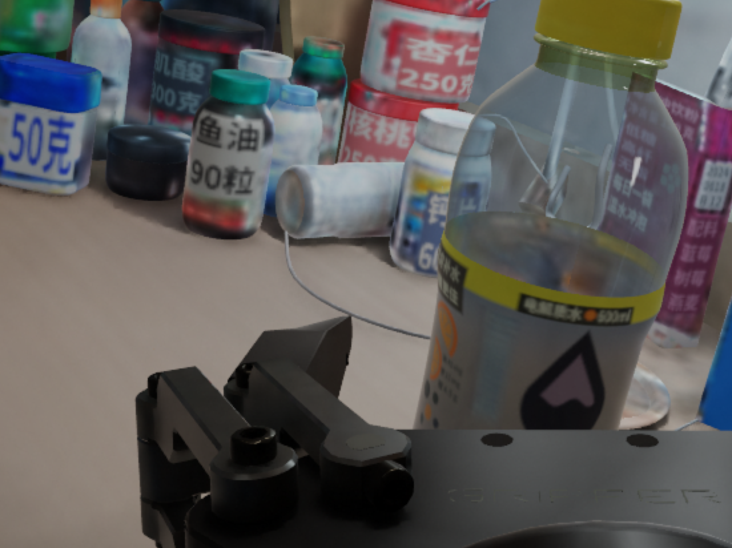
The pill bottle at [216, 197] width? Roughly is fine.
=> Approx. 0.05 m.
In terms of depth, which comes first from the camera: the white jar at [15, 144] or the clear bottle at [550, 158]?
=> The clear bottle.
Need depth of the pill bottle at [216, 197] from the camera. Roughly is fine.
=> Approx. 0.67 m.
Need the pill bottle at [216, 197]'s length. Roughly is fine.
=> Approx. 0.12 m.
